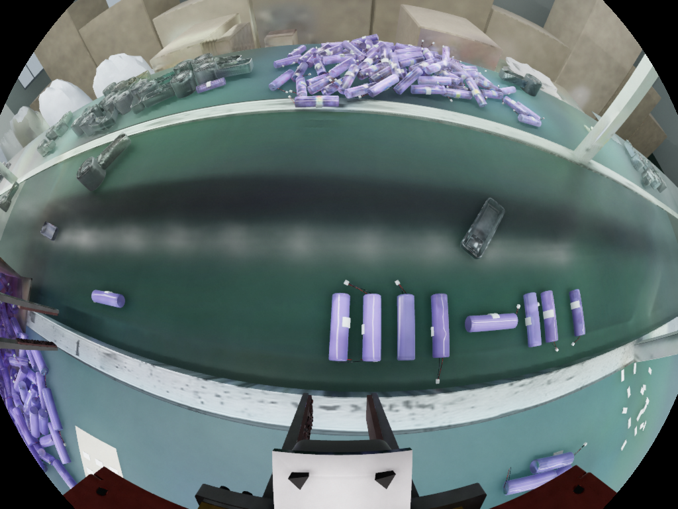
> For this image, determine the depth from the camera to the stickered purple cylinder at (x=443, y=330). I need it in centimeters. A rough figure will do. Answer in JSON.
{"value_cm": 23}
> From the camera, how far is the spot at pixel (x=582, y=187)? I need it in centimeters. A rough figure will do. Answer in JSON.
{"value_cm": 35}
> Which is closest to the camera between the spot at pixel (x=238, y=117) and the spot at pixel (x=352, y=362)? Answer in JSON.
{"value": "spot at pixel (x=352, y=362)"}
